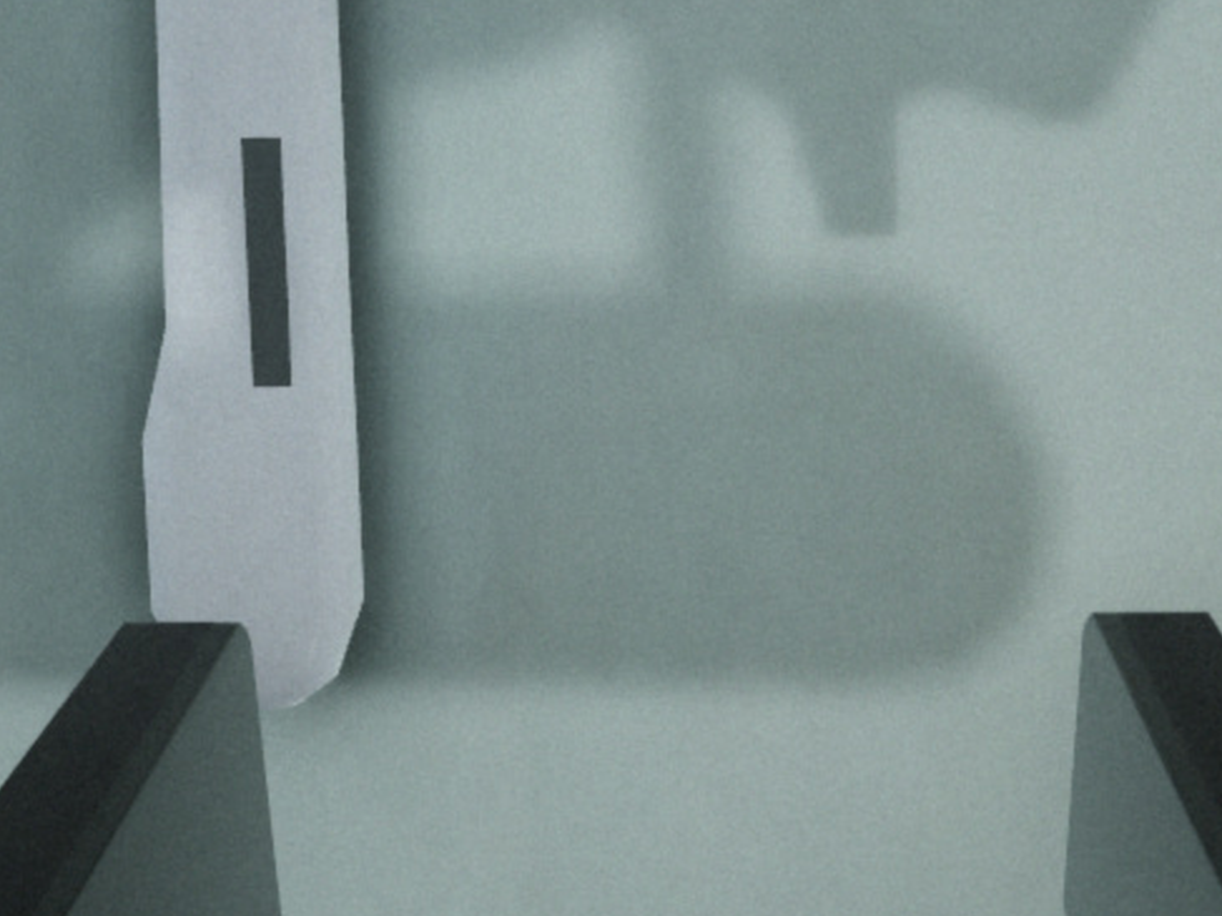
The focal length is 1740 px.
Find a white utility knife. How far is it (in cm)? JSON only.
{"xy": [224, 86], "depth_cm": 16.3}
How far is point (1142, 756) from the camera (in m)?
0.085
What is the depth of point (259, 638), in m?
0.168
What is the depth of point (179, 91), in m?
0.163
